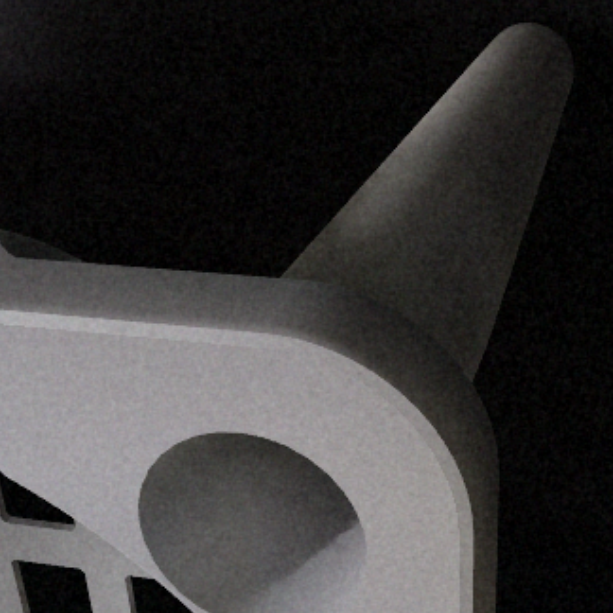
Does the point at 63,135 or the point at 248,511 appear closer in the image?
the point at 248,511

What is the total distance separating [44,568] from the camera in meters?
0.309

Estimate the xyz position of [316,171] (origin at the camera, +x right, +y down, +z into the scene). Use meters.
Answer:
(0.002, -0.027, 0.241)

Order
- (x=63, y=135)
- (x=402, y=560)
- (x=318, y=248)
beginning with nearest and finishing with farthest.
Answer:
1. (x=402, y=560)
2. (x=318, y=248)
3. (x=63, y=135)

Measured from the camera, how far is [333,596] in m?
0.076

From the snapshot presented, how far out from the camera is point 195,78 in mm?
242

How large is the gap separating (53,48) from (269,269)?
0.062 metres

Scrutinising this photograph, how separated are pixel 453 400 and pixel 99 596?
7.5 cm

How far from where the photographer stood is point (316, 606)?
7.6cm

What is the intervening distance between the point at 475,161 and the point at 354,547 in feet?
0.166

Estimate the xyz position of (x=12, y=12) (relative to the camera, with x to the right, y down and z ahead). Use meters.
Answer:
(-0.059, -0.059, 0.250)

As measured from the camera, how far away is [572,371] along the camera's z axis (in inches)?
9.41

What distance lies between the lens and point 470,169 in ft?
0.379

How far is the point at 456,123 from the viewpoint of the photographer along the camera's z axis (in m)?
0.130

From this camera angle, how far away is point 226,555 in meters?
0.081

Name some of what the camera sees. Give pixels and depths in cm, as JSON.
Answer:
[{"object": "white plastic rack", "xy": [207, 449], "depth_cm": 8.4}]

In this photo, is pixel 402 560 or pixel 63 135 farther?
pixel 63 135
